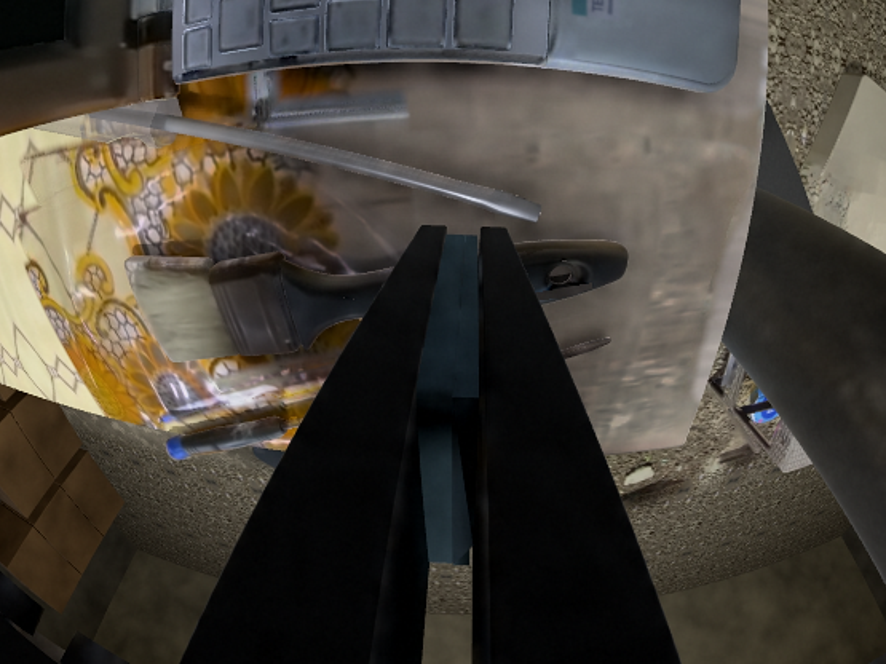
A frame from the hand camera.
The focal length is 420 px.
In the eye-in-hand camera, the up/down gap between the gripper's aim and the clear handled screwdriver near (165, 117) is 1.6 inches up.
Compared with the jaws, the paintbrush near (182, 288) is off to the left.
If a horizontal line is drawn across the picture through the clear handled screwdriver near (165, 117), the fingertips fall below it.
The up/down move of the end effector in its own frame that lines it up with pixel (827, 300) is 2.5 inches down.
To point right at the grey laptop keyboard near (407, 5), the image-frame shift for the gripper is up.
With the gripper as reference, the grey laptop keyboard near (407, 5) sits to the left.
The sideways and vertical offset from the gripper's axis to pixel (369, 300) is 1.4 inches left and 1.2 inches down.
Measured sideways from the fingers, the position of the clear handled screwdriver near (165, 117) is 4.1 inches left.
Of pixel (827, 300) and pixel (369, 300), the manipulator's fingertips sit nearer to pixel (369, 300).
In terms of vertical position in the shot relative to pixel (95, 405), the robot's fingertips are further up.
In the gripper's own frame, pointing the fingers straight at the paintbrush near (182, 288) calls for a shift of 4.5 inches left and 1.1 inches down.
